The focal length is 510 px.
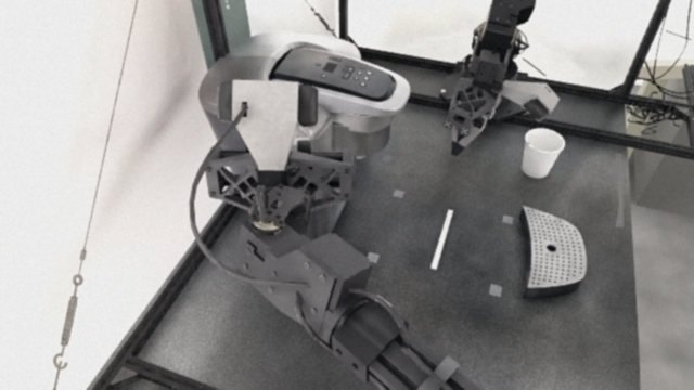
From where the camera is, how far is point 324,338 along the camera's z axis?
37.3 centimetres

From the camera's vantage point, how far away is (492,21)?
778mm

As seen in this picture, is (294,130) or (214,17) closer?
(294,130)

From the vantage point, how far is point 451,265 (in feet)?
3.003

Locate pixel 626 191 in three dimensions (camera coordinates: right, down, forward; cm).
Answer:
(56.6, -0.8, 104.0)

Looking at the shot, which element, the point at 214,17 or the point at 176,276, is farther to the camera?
the point at 176,276

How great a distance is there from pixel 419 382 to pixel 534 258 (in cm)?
60.9

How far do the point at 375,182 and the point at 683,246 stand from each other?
4.706 feet

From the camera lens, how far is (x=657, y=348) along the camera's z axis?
1595 millimetres

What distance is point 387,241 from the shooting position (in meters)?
0.957

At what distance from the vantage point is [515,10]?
0.788 metres

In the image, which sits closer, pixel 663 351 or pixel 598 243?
pixel 598 243

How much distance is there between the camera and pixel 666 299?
1.716 metres

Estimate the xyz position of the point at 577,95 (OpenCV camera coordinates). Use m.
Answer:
(0.571, -0.246, 1.272)

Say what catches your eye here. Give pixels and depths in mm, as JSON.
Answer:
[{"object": "white cup", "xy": [536, 161], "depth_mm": 1035}]

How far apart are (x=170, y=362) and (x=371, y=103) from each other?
501 millimetres

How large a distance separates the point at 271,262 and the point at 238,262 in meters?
0.050

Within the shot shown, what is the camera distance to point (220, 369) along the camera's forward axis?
785 millimetres
